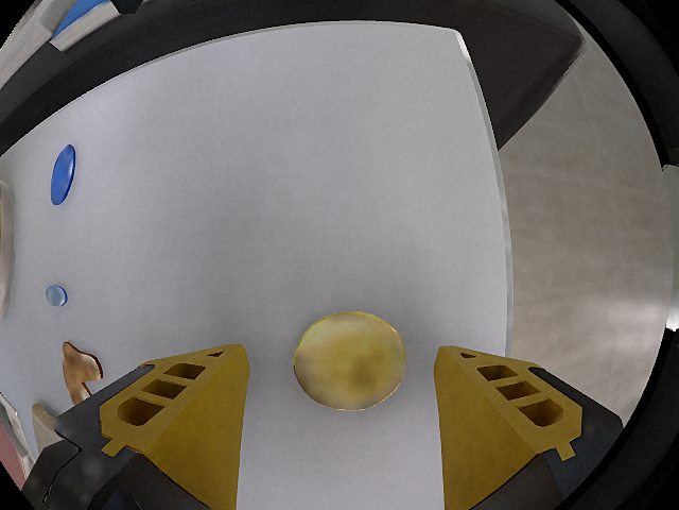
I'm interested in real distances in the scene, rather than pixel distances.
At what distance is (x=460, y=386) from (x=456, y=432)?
1.5 cm

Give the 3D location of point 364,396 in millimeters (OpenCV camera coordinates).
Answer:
(10, 59, 102)

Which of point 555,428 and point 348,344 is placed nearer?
point 555,428

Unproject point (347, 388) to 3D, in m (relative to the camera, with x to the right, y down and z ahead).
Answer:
(0.003, 0.054, 0.103)

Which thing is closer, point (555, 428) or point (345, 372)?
point (555, 428)

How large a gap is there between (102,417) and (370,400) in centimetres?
9.6

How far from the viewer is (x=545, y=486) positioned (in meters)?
0.025

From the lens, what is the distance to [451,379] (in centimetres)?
7.6

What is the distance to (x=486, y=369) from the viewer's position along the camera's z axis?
0.229 ft

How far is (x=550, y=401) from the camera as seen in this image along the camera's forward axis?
45 millimetres

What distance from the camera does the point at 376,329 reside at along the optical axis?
0.341ft

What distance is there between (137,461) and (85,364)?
14.2cm

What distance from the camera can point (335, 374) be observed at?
0.103 m

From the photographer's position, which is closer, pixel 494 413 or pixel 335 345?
pixel 494 413

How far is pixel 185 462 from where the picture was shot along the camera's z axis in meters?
0.041

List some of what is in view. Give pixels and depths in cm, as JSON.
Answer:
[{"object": "yellow disc", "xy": [347, 346], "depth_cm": 10.4}]

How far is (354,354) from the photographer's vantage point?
103 millimetres
